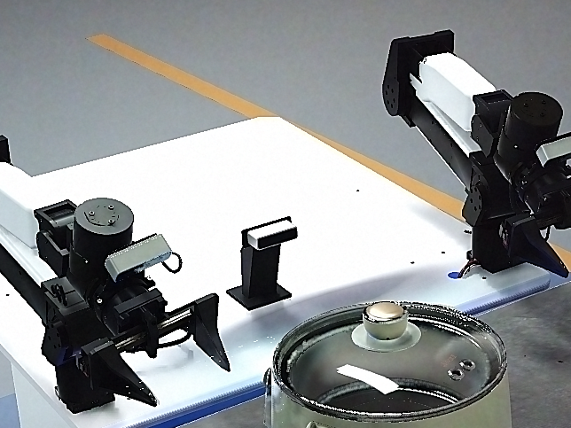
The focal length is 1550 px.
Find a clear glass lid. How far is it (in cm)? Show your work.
Position in the image: (387, 379)
Edge pixels: (272, 360), (506, 360)
Apparent span = 506 - 272 = 234 px
True span ≈ 23.5 cm
Depth = focal length * true span / apparent span = 1550 * 23.5 / 234 = 155.7 cm
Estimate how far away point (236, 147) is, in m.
2.450
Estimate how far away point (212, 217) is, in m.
2.229
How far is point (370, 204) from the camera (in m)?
2.239
